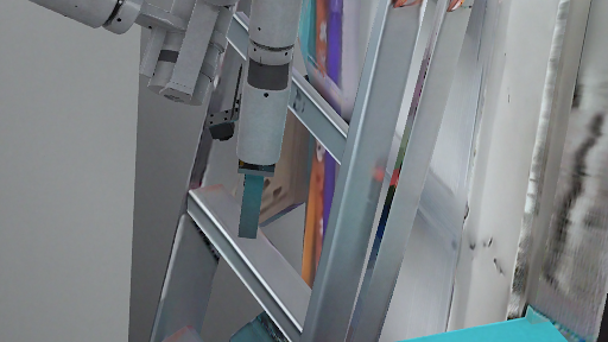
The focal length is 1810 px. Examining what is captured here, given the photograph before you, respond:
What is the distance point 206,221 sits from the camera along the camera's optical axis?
2264mm

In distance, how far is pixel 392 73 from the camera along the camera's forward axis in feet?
5.975

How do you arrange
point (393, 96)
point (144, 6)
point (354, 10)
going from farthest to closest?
point (354, 10)
point (144, 6)
point (393, 96)

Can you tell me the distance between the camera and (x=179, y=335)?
7.775 feet

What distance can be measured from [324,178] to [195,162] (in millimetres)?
170

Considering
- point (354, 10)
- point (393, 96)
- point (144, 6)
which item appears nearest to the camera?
point (393, 96)

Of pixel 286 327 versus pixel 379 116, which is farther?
pixel 286 327

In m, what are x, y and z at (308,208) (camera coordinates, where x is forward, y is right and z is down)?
(2.404, 0.006, 0.050)

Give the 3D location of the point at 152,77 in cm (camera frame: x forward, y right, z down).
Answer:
(202.7, -17.0, -10.5)

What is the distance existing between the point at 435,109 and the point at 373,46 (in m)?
0.116

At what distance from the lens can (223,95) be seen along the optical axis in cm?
224.6

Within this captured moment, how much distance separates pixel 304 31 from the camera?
2.330 meters

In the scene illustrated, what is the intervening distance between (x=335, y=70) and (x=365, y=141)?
1.357 feet

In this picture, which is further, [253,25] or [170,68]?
[170,68]

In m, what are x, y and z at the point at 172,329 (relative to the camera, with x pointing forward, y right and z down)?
(2.473, -0.180, 0.217)

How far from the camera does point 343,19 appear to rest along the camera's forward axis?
220.8 centimetres

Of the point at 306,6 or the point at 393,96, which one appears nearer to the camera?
the point at 393,96

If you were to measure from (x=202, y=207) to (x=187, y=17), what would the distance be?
0.329 meters

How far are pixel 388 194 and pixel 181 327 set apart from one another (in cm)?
63.8

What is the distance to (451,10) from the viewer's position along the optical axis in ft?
5.933

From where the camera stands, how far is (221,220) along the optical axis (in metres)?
2.217

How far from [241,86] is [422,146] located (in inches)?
16.33

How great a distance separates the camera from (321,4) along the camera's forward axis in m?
2.264
